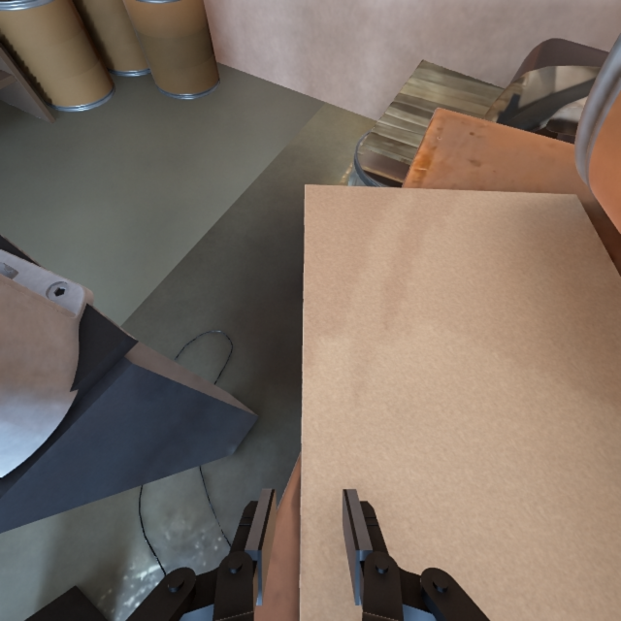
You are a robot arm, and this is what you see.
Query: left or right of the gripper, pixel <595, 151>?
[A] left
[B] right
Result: B
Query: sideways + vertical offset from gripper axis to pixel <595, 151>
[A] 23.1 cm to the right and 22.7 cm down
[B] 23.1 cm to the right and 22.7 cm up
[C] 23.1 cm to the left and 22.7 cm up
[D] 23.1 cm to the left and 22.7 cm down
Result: B
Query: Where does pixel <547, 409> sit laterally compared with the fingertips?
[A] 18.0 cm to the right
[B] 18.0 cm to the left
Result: A
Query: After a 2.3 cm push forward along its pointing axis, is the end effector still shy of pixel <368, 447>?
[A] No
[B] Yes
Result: B
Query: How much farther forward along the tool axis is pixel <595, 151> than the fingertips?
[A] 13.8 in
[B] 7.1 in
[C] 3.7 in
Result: C
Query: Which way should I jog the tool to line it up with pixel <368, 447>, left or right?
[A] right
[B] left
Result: A
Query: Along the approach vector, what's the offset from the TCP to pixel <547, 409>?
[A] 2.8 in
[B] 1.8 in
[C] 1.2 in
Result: A
